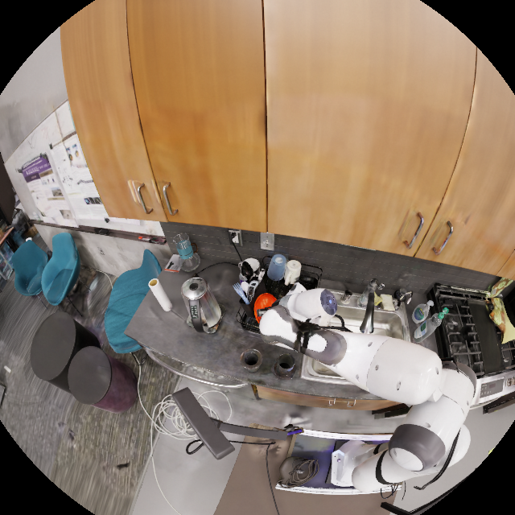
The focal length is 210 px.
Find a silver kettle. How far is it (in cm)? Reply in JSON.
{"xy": [194, 288], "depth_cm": 79.2}
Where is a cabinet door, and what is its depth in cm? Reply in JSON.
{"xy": [121, 180], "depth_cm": 57.9}
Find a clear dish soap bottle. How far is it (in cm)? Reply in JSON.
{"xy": [422, 334], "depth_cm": 73.1}
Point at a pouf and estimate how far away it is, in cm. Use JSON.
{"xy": [98, 383], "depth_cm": 101.6}
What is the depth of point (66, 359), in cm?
108.9
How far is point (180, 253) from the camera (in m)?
1.092
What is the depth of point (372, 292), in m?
0.809
